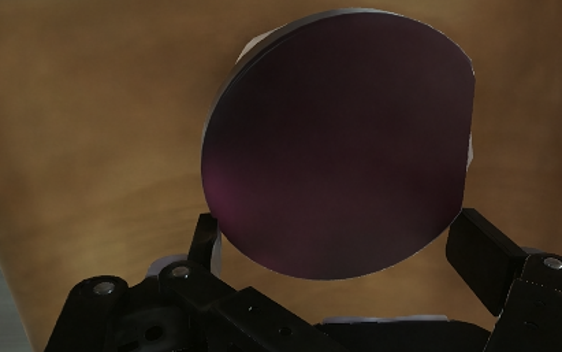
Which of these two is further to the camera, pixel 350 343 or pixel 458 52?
pixel 458 52

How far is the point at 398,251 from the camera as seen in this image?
0.154m

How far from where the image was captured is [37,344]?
0.928 ft

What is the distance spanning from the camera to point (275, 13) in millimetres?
212

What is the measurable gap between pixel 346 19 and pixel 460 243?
0.086 m

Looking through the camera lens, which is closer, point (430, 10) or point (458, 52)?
point (458, 52)

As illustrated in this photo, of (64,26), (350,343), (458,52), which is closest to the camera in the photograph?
(350,343)

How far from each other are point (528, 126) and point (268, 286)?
17.8 centimetres

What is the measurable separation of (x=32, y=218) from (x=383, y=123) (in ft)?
0.688

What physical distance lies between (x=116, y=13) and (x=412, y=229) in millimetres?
168

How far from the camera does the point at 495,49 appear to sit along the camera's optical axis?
0.227m

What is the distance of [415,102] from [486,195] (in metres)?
0.149

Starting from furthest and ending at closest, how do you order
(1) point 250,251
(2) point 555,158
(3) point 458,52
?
(2) point 555,158, (1) point 250,251, (3) point 458,52

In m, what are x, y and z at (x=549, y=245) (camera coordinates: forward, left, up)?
(0.246, -0.152, -0.040)

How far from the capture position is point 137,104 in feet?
0.724

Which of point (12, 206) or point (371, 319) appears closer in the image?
point (371, 319)

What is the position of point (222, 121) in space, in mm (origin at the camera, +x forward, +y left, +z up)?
(132, 19, 17)

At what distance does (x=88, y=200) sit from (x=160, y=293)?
0.154 metres

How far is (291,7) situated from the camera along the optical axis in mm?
212

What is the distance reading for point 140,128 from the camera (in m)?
0.225

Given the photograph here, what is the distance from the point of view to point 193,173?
23.8 centimetres

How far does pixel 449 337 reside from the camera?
0.091 metres

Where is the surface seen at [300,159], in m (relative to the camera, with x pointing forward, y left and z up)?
(0.138, -0.006, 0.005)
